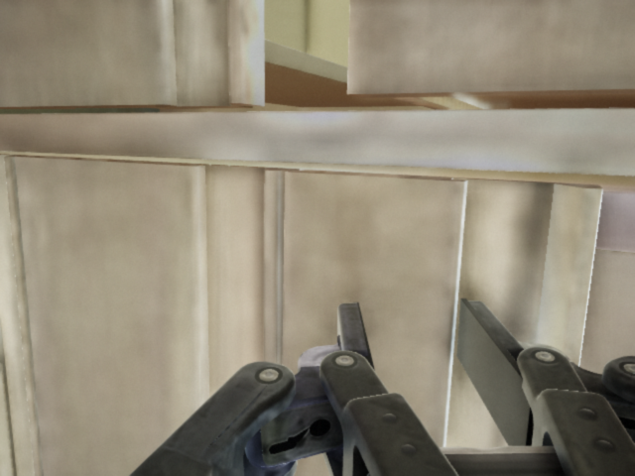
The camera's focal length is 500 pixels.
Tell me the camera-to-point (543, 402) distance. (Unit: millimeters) 99 mm
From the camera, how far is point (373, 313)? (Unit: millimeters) 175 mm
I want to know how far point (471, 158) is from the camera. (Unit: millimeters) 160 mm
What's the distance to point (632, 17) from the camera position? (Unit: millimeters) 141 mm
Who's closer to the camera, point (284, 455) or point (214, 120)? point (284, 455)
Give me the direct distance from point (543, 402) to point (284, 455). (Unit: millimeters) 58 mm
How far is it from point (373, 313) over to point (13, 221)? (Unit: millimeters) 195 mm
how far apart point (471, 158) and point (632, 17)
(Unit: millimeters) 57 mm
